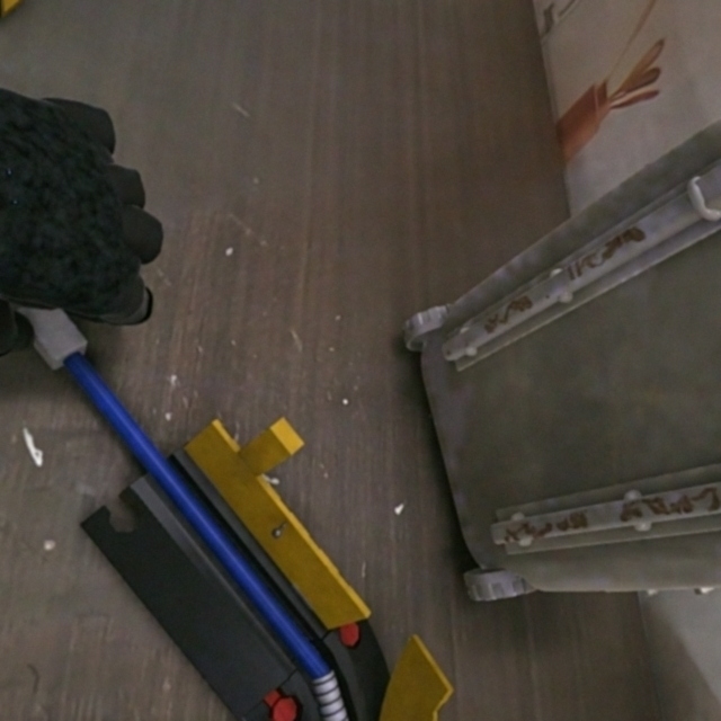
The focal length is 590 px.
<question>The point at 712,377 or the blue cable at 58,350: which one is nearer the camera?</question>
<answer>the point at 712,377</answer>
<question>What's the distance from my viewpoint to the point at 43,712?</question>
<answer>about 0.268 m</answer>
<question>Depth check: is the point at 51,399 in front of the point at 426,428 from the camera's point of view? Write 1 for yes and 0 for no.</question>
<answer>1</answer>
<question>The point at 426,428 from the blue cable at 58,350, distance?</question>
<answer>about 0.245 m</answer>
<question>which is nearer, the point at 418,633 or the point at 165,669</question>
<answer>the point at 165,669</answer>
<question>What's the camera depth reading for the point at 595,283?</question>
<answer>about 0.290 m</answer>
<question>how far away is the point at 712,377 from the point at 51,399</question>
<answer>about 0.321 m</answer>
